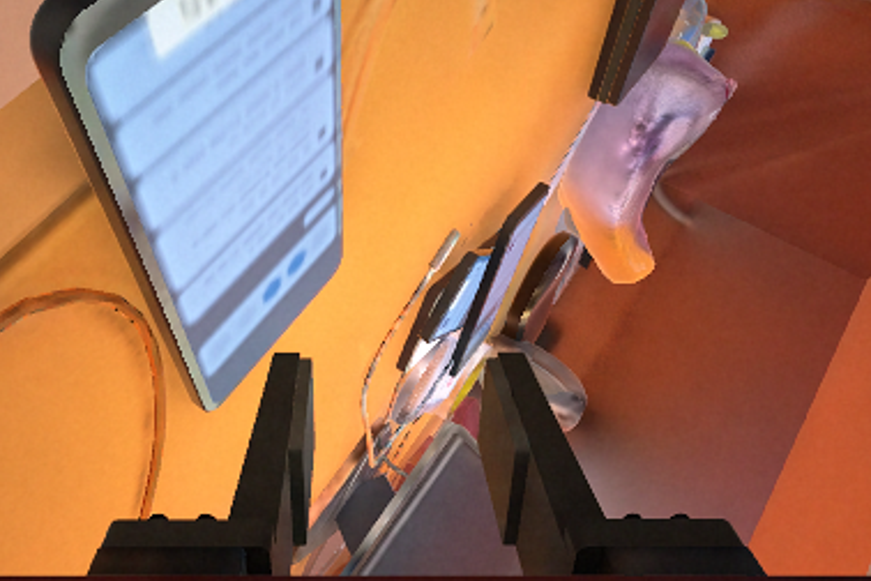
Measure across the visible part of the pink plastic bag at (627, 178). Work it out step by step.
True size: about 20.3 cm
Edge pixels: (592, 256), (689, 44)
Size in the image = sqrt((689 - 592)^2 + (256 - 44)^2) = 233 px
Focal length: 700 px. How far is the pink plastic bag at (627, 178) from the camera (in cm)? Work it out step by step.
Distance = focal length * true size / size in the image = 700 * 20.3 / 233 = 61.0 cm
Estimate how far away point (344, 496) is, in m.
0.558
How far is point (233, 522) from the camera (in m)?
0.115
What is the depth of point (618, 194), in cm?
60.8
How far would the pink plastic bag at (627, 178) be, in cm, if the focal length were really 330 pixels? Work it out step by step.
Distance = focal length * true size / size in the image = 330 * 20.3 / 233 = 28.8 cm
